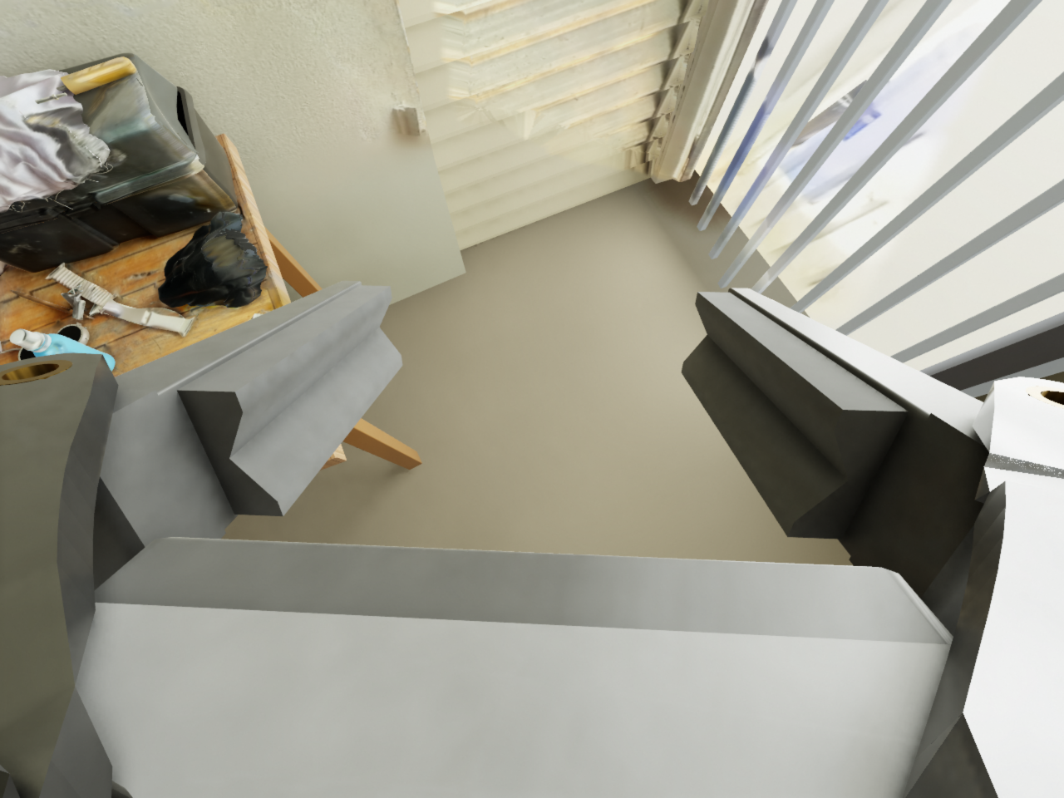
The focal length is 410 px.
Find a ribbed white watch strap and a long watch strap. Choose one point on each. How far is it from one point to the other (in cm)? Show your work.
Ribbed white watch strap: pixel (63, 272), depth ~ 67.4 cm
Long watch strap: pixel (181, 325), depth ~ 64.2 cm
Gap across the image ~ 24.2 cm
Depth gap = 67.4 - 64.2 = 3.2 cm
Distance = sqrt(gap across the image**2 + depth gap**2) = sqrt(24.2**2 + 3.2**2) = 24.4 cm
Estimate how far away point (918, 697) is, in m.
0.020
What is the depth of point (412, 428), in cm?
131.1
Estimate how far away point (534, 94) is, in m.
1.084
